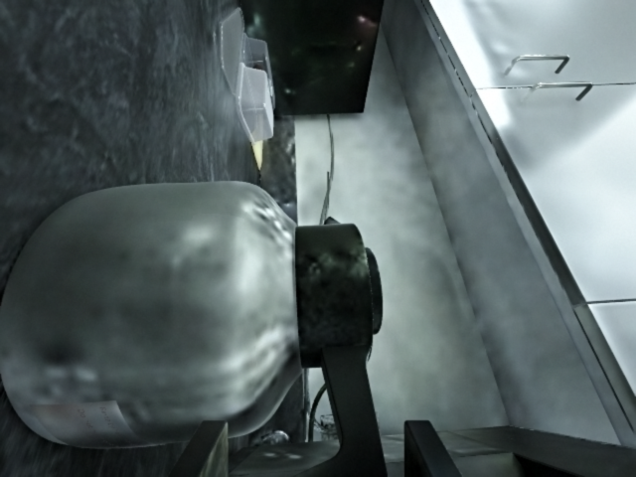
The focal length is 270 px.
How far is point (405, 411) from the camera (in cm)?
53.5
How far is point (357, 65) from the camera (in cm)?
75.3
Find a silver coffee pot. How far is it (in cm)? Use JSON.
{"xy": [216, 283], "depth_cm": 11.5}
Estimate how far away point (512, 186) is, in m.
0.419
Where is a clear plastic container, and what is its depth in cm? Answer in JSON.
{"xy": [258, 78], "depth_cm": 58.9}
